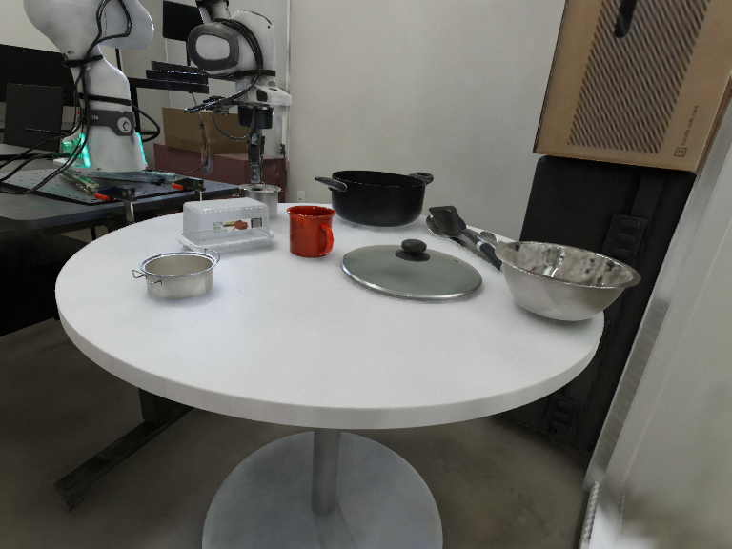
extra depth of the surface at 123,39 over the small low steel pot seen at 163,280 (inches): 16.1
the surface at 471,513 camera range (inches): 44.1
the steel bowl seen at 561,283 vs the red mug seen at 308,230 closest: steel bowl
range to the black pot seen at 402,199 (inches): 38.5
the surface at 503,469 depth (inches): 50.2
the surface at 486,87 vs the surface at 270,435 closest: surface at 270,435
